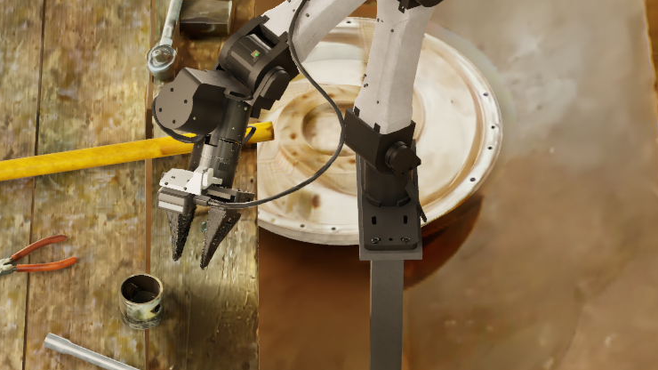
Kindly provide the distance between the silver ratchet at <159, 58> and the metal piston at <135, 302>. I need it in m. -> 0.41
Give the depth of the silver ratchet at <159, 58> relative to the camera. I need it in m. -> 4.58
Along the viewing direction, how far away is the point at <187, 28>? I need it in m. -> 4.67
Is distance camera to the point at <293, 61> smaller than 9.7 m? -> Yes
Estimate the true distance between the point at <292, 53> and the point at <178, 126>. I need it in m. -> 0.16
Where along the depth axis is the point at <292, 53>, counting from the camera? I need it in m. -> 4.07
